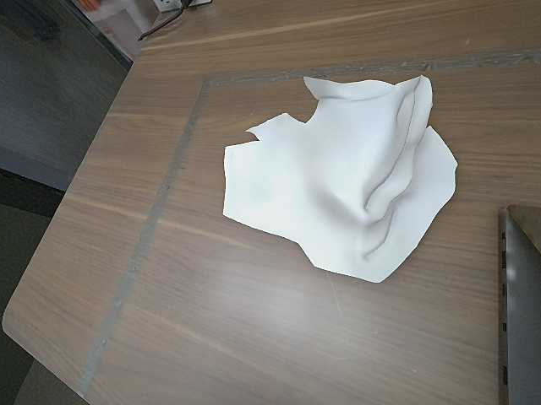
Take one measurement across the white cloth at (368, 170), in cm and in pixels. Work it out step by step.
Actual span: about 19.0 cm
Edge pixels: (273, 117), (439, 210)
Span in the image = sqrt((439 - 273)^2 + (210 - 117)^2) = 190 px
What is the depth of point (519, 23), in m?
0.231
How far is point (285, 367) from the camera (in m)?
0.198
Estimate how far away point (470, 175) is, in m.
0.200
